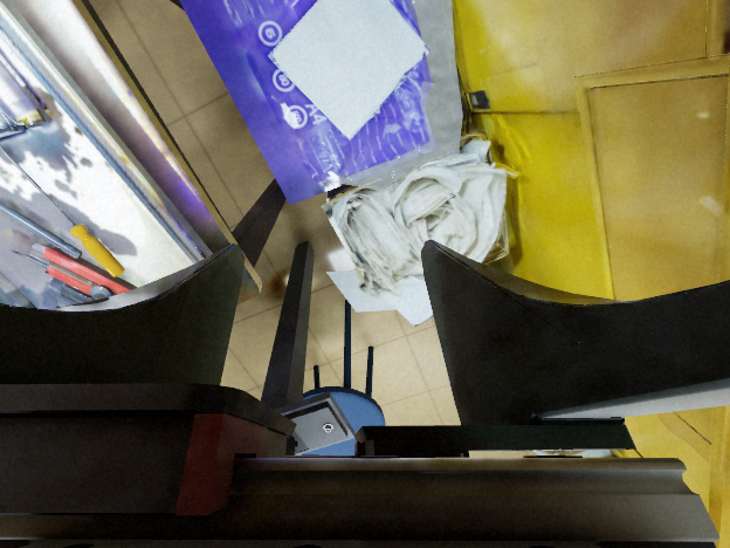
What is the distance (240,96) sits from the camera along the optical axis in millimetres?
559

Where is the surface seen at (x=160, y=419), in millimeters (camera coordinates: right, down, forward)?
(-20, 14, 28)

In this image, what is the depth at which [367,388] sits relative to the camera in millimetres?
1160

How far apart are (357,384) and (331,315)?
16.40 inches

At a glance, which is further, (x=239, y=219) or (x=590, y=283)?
(x=239, y=219)

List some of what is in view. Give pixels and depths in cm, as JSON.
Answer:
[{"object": "yellow furniture", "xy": [658, 138], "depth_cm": 35.1}, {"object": "pale grey paper sheet", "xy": [342, 34], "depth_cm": 53.9}, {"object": "purple wrapped packs", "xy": [293, 157], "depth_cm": 61.1}, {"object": "crumpled white bags", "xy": [460, 197], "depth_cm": 63.7}, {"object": "screwdriver", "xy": [80, 232], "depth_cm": 26.2}]

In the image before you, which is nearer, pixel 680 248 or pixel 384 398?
pixel 680 248

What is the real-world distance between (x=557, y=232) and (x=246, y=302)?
41.32 inches

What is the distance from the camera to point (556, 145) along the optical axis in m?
0.537

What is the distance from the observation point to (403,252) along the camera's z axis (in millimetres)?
685

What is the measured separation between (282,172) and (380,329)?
0.891 m

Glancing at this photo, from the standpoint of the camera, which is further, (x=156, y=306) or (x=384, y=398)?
(x=384, y=398)

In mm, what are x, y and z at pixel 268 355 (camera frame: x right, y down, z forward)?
(-445, 366, 1359)

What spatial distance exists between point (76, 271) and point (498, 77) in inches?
26.17

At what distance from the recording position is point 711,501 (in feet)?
1.853

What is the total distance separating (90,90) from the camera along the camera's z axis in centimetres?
25.8

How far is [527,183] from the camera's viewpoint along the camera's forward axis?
2.235 feet

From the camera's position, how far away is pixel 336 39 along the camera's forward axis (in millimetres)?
539
